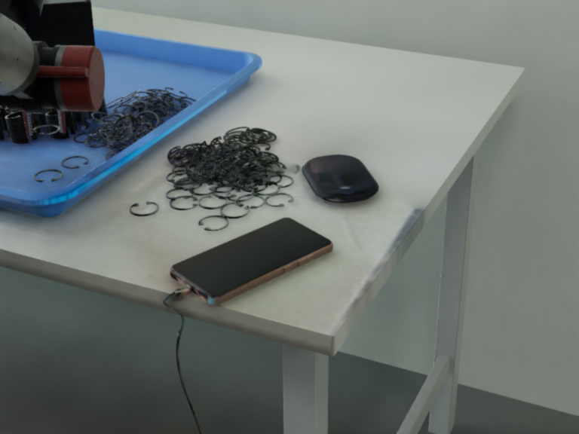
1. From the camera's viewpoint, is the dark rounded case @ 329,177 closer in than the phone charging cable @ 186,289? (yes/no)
no
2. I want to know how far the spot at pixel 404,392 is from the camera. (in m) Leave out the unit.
1.99
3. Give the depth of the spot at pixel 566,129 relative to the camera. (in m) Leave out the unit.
1.67
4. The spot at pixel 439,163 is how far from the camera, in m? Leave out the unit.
1.27
